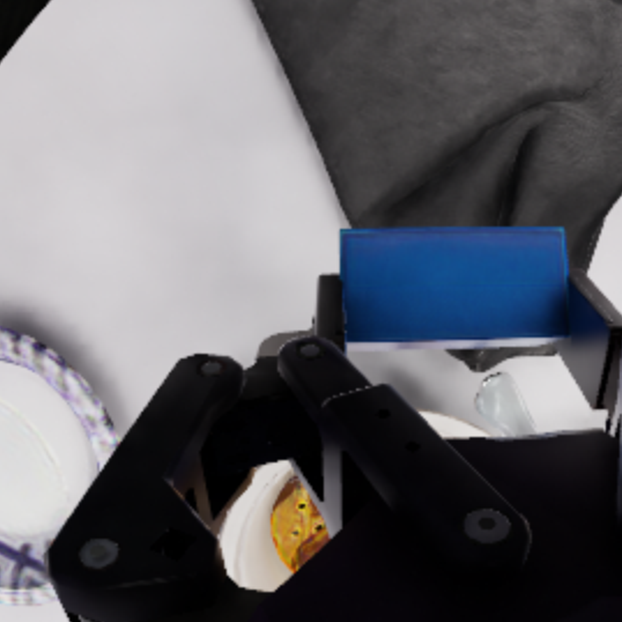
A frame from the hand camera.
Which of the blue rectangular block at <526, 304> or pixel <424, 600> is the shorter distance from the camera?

Pixel <424, 600>, it seems.

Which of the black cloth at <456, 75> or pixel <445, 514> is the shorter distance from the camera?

Pixel <445, 514>, it seems.

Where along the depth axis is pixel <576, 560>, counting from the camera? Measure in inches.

Looks like 2.9 in.

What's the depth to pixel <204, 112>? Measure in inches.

I'd estimate 12.2 in.

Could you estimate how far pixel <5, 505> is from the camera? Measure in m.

Close to 0.322 m.

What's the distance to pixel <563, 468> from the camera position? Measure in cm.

I'd estimate 9.2 cm.

